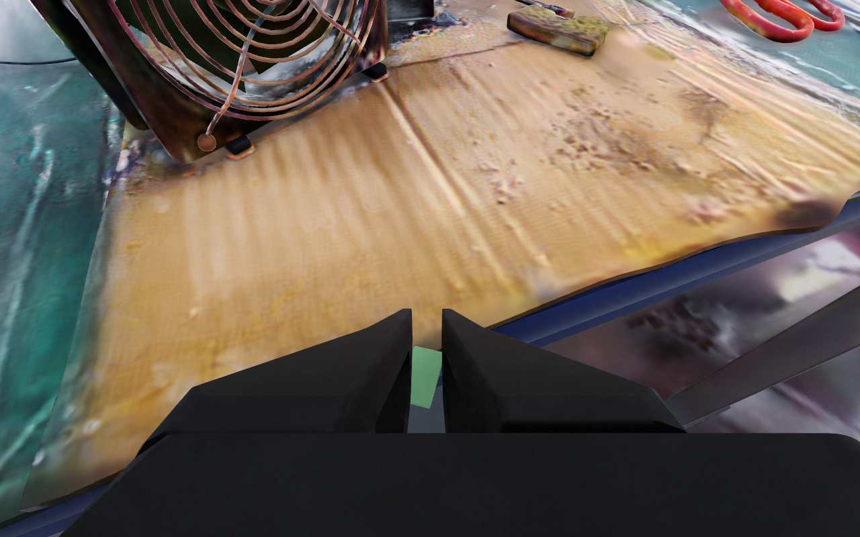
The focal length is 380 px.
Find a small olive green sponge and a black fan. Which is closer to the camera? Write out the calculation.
Small olive green sponge: pixel (594, 33), depth: about 23.7 cm
Black fan: pixel (146, 90), depth: about 14.1 cm
Depths: 14.1 < 23.7
Closer: black fan
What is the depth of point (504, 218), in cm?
15.5
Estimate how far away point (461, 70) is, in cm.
22.7
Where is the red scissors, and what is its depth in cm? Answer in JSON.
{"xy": [761, 29], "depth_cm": 25.2}
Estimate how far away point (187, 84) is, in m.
0.159
